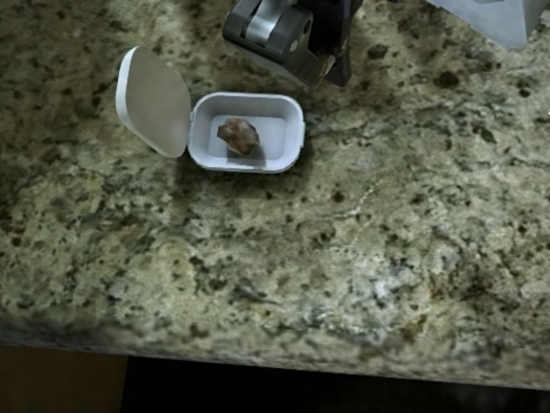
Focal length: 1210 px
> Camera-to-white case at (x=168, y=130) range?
approximately 62.1 centimeters
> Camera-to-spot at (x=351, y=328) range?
approximately 60.2 centimeters
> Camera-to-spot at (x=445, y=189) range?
approximately 62.5 centimeters
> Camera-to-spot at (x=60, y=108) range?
approximately 66.5 centimeters
